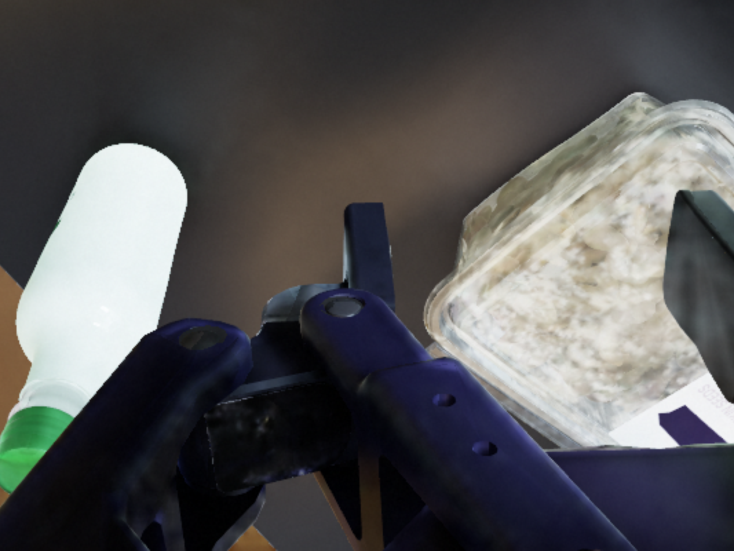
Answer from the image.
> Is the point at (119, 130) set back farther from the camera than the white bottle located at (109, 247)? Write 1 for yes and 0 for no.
1
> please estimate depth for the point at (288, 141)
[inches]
15.8 in
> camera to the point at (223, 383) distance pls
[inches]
4.5 in
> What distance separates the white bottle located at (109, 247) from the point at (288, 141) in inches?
3.9 in
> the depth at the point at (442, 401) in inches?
3.9 in
